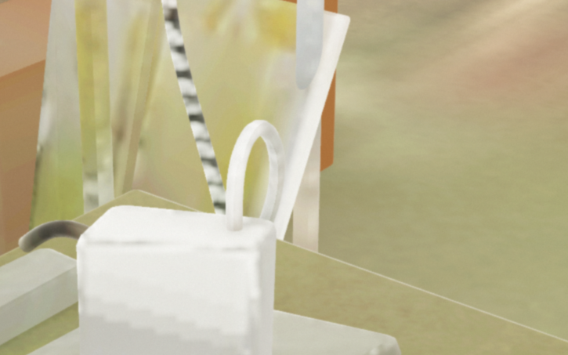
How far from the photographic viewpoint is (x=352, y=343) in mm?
610

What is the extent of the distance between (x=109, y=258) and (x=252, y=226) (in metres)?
0.052

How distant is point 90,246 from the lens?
0.542 meters

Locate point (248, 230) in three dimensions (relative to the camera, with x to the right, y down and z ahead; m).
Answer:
(-0.012, 0.019, 0.547)

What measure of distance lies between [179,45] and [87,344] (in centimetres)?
17.0

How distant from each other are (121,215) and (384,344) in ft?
0.404

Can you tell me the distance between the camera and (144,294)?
54.6 cm

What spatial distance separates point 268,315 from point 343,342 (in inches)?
2.31

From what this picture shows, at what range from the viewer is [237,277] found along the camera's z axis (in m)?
0.539

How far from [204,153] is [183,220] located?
12.3 centimetres

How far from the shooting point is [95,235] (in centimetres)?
54.3

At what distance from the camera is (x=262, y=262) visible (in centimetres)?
54.0

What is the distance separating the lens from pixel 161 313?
54.9 cm

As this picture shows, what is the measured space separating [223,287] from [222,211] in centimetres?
13.2

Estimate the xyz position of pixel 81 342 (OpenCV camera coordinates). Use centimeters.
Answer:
(-7.3, 5.9, 55.9)

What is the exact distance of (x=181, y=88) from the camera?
678 millimetres

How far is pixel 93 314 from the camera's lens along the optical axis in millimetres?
552

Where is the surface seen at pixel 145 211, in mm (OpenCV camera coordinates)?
(-50, 12, 561)
